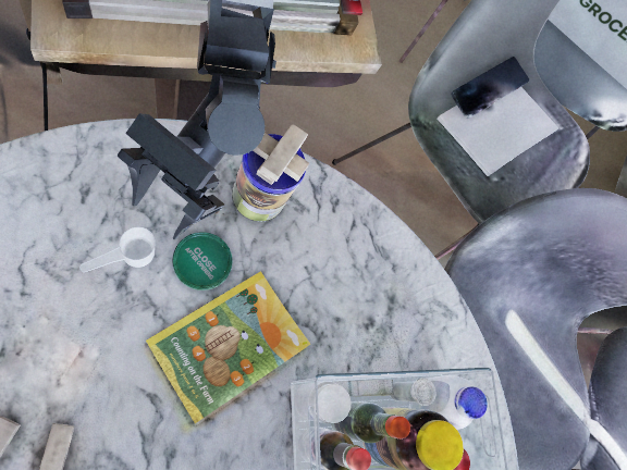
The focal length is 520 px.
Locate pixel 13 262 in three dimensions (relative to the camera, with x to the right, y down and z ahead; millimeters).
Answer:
(-404, 37, 679)

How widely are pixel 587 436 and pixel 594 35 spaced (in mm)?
1068

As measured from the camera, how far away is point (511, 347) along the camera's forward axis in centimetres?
122.0

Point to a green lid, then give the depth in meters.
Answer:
(209, 268), 0.750 meters

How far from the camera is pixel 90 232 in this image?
720 mm

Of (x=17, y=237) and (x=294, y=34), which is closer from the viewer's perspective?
(x=17, y=237)

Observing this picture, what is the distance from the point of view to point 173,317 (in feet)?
2.362

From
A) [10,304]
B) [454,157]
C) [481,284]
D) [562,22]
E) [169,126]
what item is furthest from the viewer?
[562,22]

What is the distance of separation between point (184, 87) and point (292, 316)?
0.534m

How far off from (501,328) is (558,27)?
91.4cm

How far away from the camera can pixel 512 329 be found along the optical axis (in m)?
1.234

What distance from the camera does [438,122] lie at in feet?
4.409

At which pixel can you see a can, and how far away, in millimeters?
(278,200), 709 millimeters

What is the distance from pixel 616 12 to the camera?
1398 mm

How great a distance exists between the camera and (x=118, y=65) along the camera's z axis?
35.30 inches

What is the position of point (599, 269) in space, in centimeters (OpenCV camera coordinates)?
(60.7, 7.3, 112.2)

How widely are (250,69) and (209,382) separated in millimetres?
412

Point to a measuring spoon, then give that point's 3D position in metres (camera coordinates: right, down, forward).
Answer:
(134, 256), at (-0.256, 0.030, 0.727)

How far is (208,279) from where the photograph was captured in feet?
2.445

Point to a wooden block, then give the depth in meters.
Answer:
[1, 438], 0.606 meters

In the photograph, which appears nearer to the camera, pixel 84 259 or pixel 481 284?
pixel 84 259
